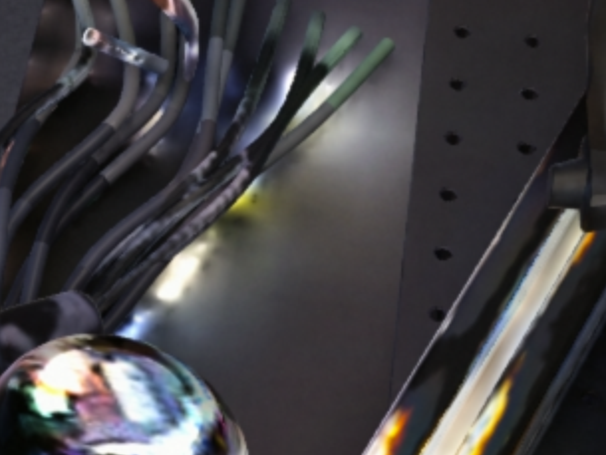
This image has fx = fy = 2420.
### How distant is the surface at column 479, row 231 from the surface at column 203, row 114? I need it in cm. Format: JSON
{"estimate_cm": 10.5}

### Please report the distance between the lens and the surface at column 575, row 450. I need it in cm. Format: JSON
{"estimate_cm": 75.3}

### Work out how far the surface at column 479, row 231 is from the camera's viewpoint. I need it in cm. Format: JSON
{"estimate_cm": 80.5}

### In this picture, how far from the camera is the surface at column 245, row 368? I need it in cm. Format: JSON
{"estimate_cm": 77.8}

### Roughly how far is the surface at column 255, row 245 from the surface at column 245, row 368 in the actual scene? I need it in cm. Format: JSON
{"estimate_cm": 5.1}

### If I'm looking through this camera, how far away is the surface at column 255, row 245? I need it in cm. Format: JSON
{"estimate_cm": 81.0}

